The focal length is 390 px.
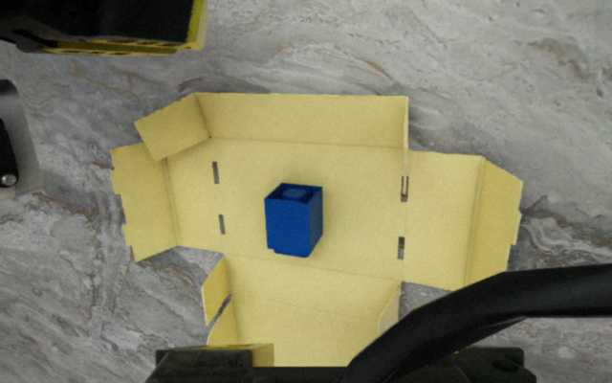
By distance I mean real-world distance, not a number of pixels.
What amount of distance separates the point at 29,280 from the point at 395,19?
1.544 ft

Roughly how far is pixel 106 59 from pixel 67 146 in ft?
0.318

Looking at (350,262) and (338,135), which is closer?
(338,135)

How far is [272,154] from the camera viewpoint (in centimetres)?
28.6

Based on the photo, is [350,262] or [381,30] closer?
[381,30]

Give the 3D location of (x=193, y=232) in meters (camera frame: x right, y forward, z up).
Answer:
(-0.096, 0.338, -0.035)

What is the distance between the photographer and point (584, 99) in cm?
21.4

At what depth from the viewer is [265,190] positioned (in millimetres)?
298

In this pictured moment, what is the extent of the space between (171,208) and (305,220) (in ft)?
0.446

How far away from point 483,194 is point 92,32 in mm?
215

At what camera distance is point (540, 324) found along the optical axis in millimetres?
268

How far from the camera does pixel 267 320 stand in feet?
1.129

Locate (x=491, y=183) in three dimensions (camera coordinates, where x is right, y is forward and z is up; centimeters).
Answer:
(10.7, 22.8, 0.5)

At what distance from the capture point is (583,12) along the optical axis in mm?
201

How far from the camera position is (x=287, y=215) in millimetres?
262

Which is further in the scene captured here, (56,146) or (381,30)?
(56,146)

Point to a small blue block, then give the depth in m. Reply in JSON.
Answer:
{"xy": [293, 237], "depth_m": 0.267}

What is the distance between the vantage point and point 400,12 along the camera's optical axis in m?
0.228
